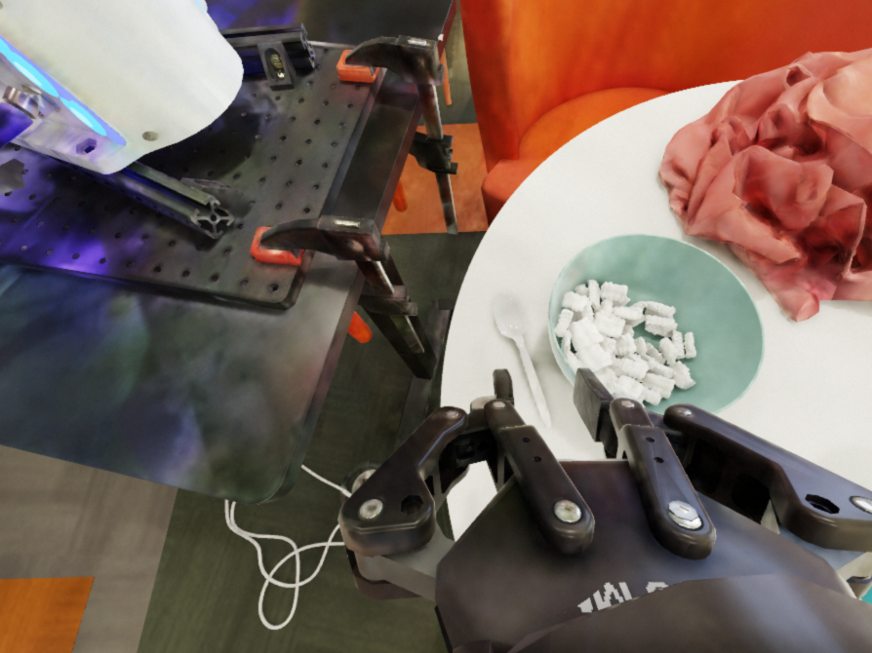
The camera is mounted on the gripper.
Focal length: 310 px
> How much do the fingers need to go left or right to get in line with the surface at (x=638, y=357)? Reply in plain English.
11.8 cm right.
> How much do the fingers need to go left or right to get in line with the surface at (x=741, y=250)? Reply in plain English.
25.3 cm right.
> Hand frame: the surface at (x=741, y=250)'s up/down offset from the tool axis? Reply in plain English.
Jog 5.7 cm up.
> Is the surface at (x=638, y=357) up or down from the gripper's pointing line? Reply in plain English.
You'd move down.
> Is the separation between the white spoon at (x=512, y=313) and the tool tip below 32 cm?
Yes
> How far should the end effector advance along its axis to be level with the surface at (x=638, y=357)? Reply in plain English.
12.6 cm or so.
